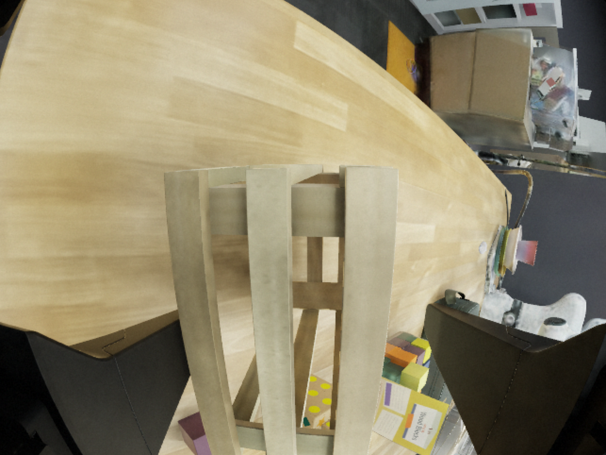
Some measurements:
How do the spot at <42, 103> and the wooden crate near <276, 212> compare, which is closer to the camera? wooden crate near <276, 212>
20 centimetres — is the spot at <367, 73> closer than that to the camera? Nope.
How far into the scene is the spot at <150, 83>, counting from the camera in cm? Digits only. 15.4
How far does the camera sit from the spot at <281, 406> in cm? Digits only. 8.7
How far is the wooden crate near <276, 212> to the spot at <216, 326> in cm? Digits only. 3.9
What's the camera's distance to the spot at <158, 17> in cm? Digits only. 14.6
